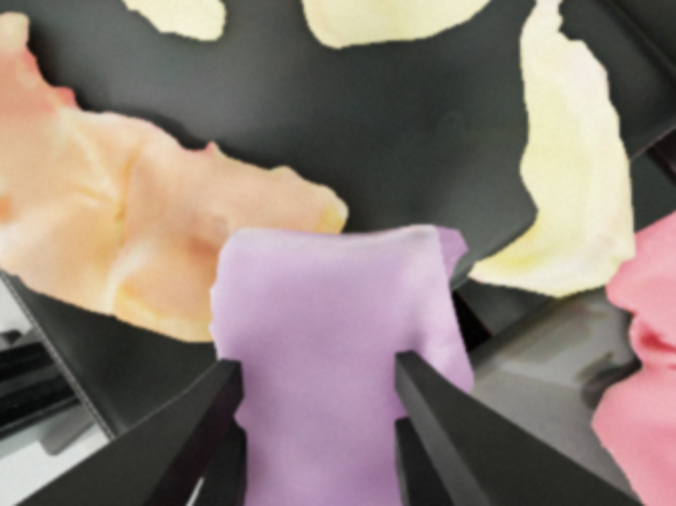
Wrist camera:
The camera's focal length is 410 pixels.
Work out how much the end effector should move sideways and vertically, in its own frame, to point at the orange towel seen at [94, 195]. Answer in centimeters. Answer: Move 16.7 cm to the left and 2.7 cm down.
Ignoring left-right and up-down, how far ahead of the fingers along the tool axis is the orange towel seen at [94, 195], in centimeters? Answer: 21.2 cm from the fingertips.
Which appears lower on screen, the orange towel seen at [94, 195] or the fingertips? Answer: In the camera image, the fingertips appear lower than the orange towel seen at [94, 195].
